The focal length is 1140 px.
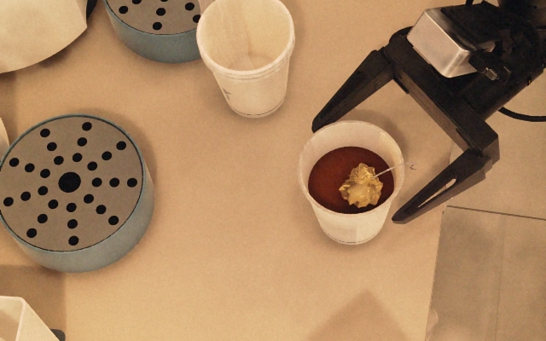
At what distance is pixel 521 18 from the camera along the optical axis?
730 mm

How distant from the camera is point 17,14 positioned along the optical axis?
2.865 feet

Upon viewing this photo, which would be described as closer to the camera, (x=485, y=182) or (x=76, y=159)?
(x=76, y=159)

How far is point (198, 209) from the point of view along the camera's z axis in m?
0.895

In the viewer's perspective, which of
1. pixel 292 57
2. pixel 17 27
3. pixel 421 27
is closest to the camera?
pixel 421 27

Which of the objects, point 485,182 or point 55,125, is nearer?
point 55,125

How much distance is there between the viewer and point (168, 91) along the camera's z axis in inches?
37.03

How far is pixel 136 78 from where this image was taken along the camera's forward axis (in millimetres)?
948

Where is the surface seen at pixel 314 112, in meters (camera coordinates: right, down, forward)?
(0.034, -0.047, 0.923)

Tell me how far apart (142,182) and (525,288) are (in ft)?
3.456

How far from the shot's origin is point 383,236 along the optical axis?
87.4cm

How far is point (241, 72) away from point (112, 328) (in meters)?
0.216

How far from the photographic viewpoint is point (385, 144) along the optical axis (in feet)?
2.700

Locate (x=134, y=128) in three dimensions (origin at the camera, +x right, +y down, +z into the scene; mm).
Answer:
(-113, -34, 929)

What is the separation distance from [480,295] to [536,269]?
98mm

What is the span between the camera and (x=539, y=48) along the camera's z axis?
72.1cm

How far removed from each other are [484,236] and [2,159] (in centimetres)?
109.2
